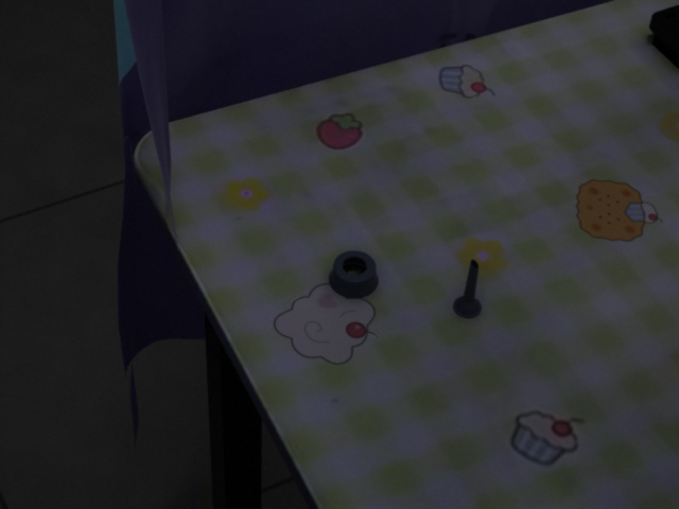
Say the depth of the grey coupler ring at (338, 279). In millimeters, please.
Answer: 962
Estimate how far from the lens the spot at (413, 308) is. In millimeters, please.
Answer: 963
How far away from the viewer does the spot at (328, 214) sit, in millimeters?
Answer: 1022
